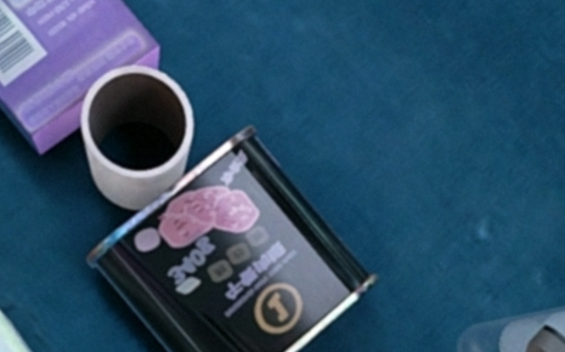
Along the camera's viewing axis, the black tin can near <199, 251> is 506 mm out.
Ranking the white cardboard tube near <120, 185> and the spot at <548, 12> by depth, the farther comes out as the spot at <548, 12>.
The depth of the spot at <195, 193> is 510 mm.
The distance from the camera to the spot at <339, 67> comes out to 580 mm.
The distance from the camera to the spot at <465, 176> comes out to 579 mm.
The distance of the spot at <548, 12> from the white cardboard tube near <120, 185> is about 253 mm.
